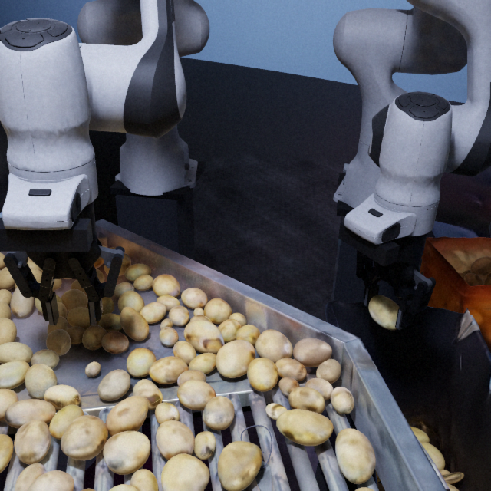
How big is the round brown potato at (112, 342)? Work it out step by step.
Physical span ≈ 3.7 cm
Edges: (101, 342), (128, 342)
Apparent span = 128 - 101 = 27 px
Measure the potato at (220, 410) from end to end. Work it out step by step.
Physical span ≈ 4.0 cm
Edges: (211, 428), (227, 397)
Apparent span = √((227 - 211)² + (428 - 397)²) = 35 px
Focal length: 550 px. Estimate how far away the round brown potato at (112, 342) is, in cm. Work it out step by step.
Depth = focal length × physical span / apparent span = 550 × 3.7 / 27 = 75.4 cm
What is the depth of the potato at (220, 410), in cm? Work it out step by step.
Depth = focal length × physical span / apparent span = 550 × 4.0 / 35 = 62.9 cm
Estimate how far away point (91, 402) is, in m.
0.68
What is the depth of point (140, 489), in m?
0.55
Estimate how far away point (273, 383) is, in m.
0.69
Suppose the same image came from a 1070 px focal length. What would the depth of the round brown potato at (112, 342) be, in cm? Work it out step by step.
Depth = focal length × physical span / apparent span = 1070 × 3.7 / 27 = 146.6 cm
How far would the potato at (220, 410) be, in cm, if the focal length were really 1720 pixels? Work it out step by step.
Depth = focal length × physical span / apparent span = 1720 × 4.0 / 35 = 196.6 cm
